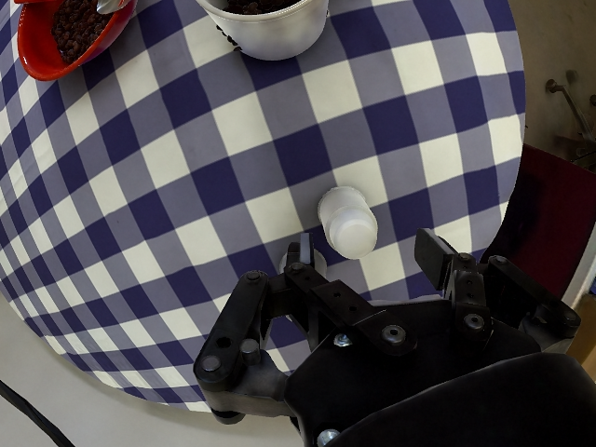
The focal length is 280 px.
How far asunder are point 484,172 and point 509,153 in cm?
4.0

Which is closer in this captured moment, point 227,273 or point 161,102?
point 161,102

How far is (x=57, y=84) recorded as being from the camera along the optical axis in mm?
204

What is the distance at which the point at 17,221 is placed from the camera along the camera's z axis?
26.2 centimetres

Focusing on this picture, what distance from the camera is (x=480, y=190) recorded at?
0.783ft

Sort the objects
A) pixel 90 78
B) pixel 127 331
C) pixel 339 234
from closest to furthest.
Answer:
pixel 339 234 < pixel 90 78 < pixel 127 331

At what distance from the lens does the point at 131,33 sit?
19.2 cm

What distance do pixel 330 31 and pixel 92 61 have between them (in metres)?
0.238

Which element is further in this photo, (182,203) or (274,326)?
(274,326)

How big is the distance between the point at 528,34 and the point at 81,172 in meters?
1.547

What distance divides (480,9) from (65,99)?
440 millimetres

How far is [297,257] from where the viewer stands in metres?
0.138

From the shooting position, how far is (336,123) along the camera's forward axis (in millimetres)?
224

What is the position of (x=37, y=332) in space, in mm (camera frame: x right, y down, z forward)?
(-498, 209, 341)

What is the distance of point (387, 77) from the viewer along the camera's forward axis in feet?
0.683

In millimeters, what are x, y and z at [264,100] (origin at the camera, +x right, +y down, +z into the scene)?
(-28, -103, 218)

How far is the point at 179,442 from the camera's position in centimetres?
41.4
